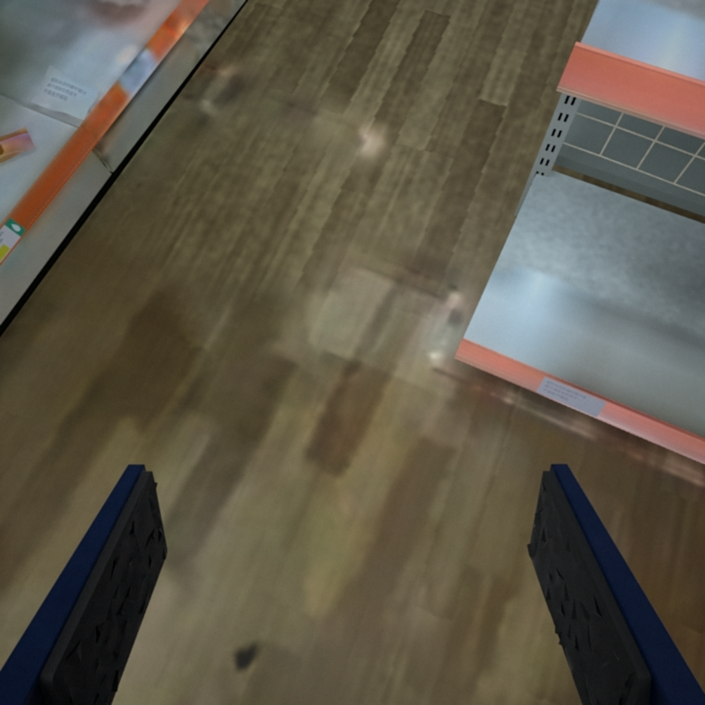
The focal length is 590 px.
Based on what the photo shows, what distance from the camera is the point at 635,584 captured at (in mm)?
104

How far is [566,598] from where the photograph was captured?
11.8 centimetres

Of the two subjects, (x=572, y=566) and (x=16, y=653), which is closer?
(x=16, y=653)

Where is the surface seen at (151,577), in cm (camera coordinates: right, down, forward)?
(-4.5, 5.0, 13.2)

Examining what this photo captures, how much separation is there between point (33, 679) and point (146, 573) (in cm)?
4.1

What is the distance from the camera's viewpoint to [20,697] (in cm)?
8.6

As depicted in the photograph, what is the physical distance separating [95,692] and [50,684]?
0.67 inches

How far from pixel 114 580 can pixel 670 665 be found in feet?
0.314

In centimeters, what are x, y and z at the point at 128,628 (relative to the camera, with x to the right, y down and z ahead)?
(-4.4, 5.5, 11.8)

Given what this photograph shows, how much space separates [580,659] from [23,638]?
3.82 inches

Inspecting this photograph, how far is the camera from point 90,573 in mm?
107

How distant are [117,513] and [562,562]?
0.091 m

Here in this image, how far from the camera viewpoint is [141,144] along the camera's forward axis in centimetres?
121.7

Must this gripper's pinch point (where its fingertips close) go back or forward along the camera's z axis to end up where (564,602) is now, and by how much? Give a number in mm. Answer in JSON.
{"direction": "back", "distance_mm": 19}

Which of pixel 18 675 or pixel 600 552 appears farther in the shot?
pixel 600 552

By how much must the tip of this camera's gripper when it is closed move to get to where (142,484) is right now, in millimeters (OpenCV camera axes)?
(-45, -9, -11)

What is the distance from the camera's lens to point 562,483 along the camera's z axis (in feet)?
0.421

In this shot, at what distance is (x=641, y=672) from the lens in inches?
3.55

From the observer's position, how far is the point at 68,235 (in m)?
1.133

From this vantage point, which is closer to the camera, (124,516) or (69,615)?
(69,615)

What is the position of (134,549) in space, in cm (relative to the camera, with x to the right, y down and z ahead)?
(-4.5, 4.0, 12.2)

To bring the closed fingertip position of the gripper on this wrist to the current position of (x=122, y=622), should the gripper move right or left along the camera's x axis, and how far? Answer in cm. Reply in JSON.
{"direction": "left", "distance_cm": 4.4}

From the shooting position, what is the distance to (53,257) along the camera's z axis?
1.115 metres

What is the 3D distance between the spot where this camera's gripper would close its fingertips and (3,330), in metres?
1.115

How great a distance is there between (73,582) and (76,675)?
0.59 inches
